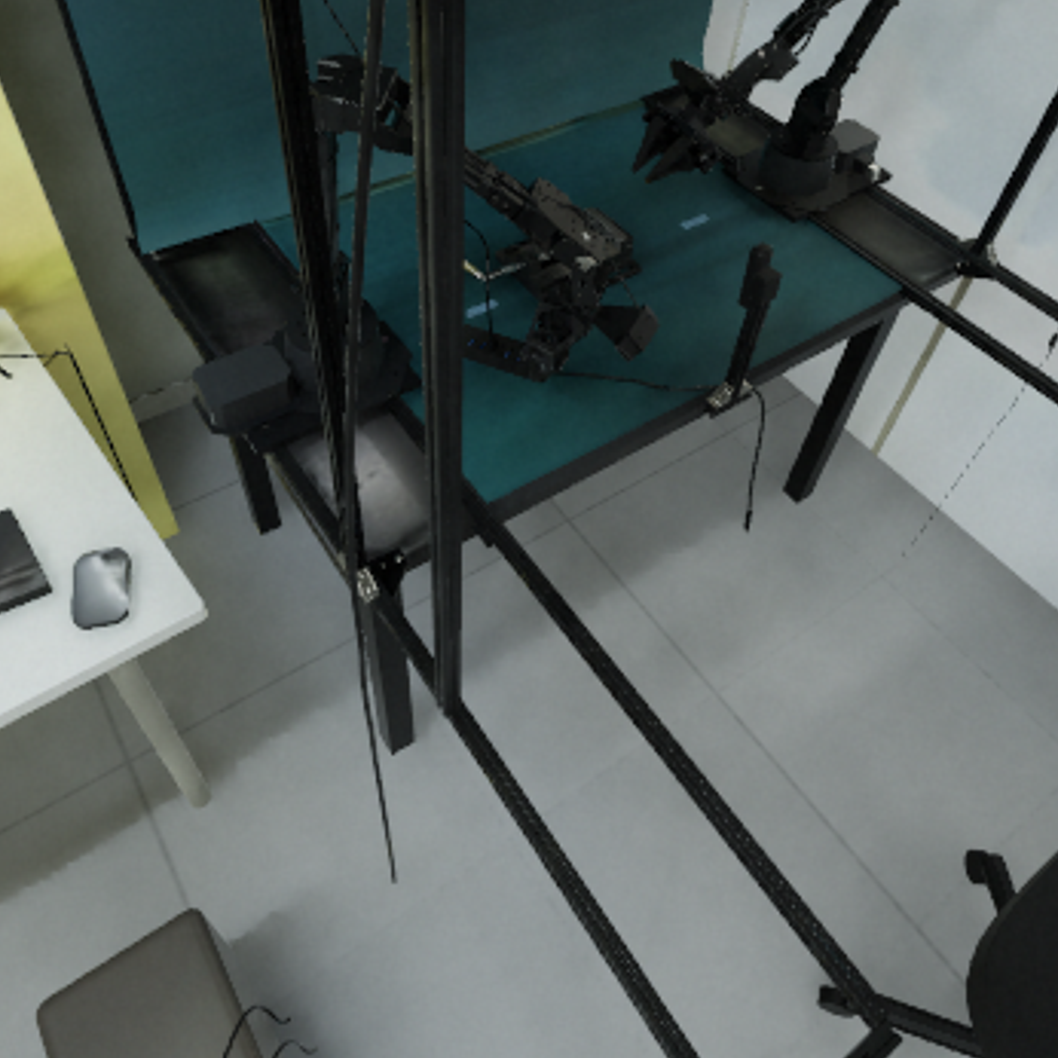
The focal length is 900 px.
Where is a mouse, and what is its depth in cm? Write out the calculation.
Position in the image: (93, 582)
Edges: (100, 550), (100, 626)
Span in pixels = 626 - 550 = 76 px
Physical span: about 9.0 cm
Distance from the camera = focal length * physical span / span in pixels = 900 * 9.0 / 76 = 106.6 cm
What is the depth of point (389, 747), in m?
1.666
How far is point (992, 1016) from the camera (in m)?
1.048
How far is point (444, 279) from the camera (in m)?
0.523
